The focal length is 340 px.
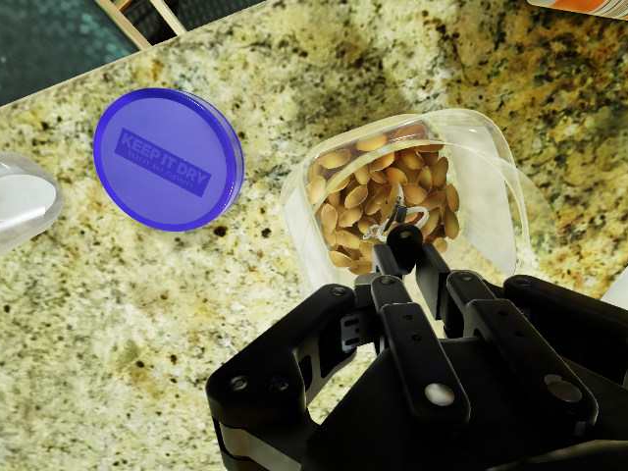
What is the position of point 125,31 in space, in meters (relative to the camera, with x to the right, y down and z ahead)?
(-0.330, -0.359, 0.623)

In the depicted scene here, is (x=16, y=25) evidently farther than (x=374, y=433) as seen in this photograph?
Yes

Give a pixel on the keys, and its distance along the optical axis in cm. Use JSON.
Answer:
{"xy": [406, 240], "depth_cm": 15.7}

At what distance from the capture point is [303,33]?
26.3 cm

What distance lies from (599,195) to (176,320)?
412 mm

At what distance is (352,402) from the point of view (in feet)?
0.253

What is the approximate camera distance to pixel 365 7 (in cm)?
25.4

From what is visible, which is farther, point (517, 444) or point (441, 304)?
point (441, 304)

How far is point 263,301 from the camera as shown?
339mm

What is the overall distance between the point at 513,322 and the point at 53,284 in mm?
400

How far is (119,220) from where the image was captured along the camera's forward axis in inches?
12.66

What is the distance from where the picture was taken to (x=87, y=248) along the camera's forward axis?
33.3 centimetres

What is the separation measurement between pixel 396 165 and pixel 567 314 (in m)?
0.179

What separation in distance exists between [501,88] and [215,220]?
0.873 ft

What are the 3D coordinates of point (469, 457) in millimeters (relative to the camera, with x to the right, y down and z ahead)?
(29, 42, 62)

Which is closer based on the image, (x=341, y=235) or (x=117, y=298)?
(x=341, y=235)

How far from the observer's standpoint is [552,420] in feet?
0.209

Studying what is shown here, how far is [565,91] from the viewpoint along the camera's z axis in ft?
0.857
